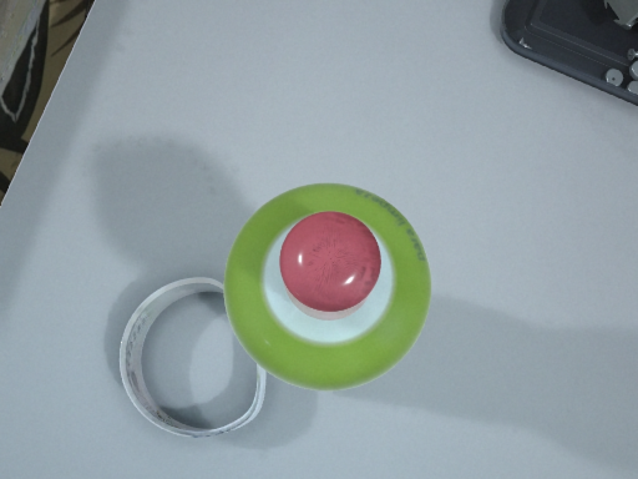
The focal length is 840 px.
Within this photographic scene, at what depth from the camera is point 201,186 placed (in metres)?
0.472

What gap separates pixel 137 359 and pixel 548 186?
246 millimetres

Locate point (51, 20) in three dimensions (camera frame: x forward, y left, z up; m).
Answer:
(0.633, 0.203, 0.166)

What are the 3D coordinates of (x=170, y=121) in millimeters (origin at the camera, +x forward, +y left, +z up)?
(479, 85, 68)

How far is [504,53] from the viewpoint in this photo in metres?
0.485

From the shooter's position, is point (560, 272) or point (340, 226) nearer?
point (340, 226)

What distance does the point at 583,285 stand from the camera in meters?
0.460

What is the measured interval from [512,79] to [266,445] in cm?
24.9

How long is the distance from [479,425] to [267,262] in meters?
0.235

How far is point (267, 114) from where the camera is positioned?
1.573 ft

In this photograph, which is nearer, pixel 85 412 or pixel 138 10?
pixel 85 412

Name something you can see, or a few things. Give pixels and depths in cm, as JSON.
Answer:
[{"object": "white tape roll", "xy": [203, 285], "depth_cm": 43.4}]

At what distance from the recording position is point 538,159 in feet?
1.554

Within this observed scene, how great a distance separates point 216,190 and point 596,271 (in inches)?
8.52

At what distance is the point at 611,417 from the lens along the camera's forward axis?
0.447 meters

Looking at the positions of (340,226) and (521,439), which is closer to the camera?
(340,226)

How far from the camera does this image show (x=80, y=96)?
482 mm

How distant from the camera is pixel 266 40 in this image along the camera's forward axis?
19.20 inches
